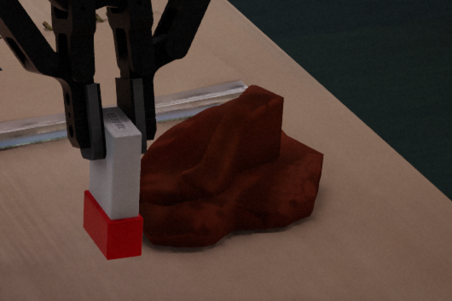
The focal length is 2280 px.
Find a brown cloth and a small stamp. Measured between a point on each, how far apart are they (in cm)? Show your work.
Brown cloth: pixel (272, 183), depth ≈ 128.1 cm
Small stamp: pixel (116, 193), depth ≈ 111.1 cm
Difference across the image ≈ 8.7 cm
Depth difference = 128.1 - 111.1 = 17.0 cm
Distance = sqrt(difference across the image^2 + depth difference^2) = sqrt(8.7^2 + 17.0^2) = 19.1 cm
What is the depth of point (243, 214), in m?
1.268
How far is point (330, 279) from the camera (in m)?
1.224
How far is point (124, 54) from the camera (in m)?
1.128
